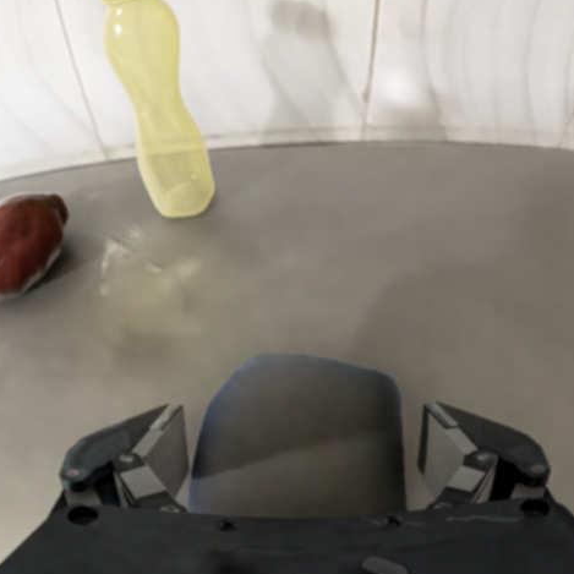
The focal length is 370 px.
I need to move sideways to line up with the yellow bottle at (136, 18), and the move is 8 cm to the left.
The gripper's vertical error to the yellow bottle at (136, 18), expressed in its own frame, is 18 cm up.
